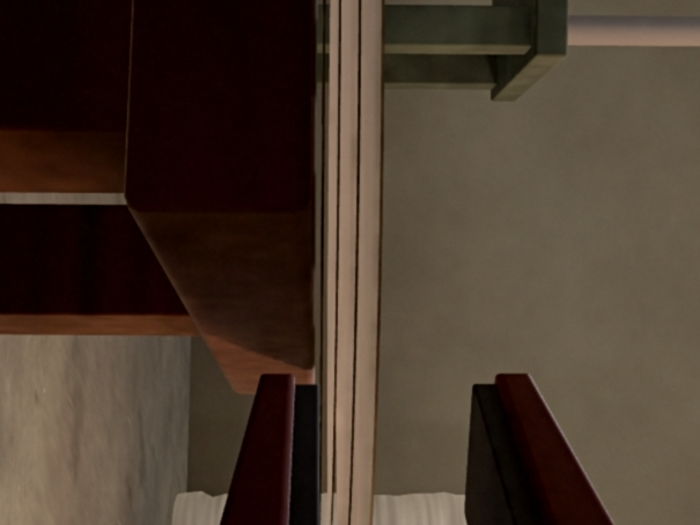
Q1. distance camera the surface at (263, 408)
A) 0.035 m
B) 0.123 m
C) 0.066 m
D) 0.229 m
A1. B) 0.123 m

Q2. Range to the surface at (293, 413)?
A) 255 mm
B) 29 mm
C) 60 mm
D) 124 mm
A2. D) 124 mm

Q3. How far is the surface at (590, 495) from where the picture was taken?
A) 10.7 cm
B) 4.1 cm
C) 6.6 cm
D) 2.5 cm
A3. A) 10.7 cm

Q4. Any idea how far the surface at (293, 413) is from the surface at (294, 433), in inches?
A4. 0.2 in.

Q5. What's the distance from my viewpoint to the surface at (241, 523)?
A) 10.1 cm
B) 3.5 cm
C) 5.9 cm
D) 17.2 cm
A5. A) 10.1 cm

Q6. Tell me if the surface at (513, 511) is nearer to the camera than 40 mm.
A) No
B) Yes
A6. A) No

